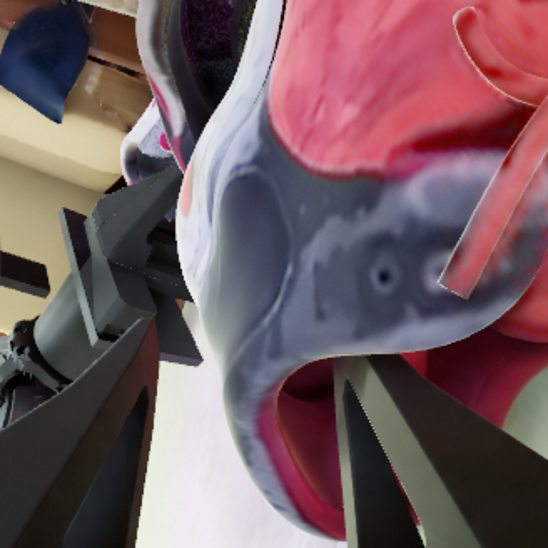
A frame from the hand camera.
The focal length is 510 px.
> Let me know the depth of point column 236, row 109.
11.1 centimeters.
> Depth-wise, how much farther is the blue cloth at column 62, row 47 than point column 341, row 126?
67.3 centimeters.
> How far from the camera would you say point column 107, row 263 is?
22.8 centimeters.
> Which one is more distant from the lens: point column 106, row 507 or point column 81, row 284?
Point column 81, row 284.
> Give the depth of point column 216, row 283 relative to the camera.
11.2 centimeters.
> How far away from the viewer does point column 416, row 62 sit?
6.4 centimeters.
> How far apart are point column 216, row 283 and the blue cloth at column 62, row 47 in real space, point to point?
81.6 centimeters.
